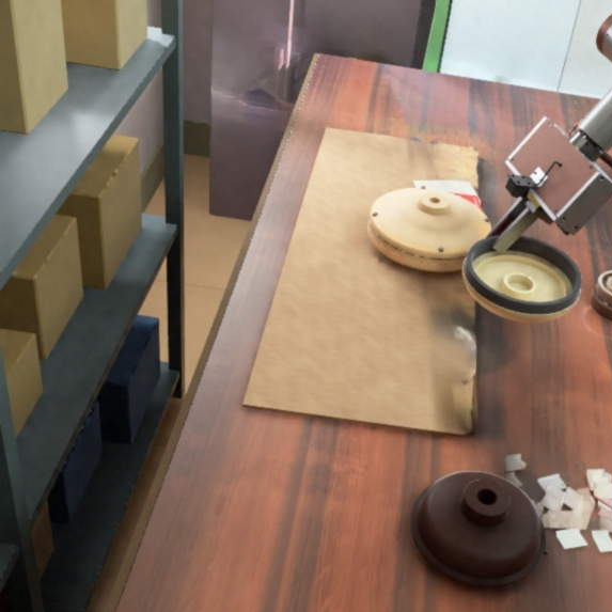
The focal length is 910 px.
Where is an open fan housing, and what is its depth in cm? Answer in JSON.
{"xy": [546, 287], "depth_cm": 121.0}
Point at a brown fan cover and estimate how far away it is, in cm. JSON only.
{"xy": [463, 526], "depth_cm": 90.6}
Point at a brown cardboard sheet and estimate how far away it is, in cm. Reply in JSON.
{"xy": [341, 293], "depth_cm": 124.4}
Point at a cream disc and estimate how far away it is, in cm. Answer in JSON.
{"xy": [406, 223], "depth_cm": 130.4}
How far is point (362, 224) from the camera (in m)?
1.391
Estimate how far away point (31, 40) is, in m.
1.234
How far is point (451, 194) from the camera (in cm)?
140.1
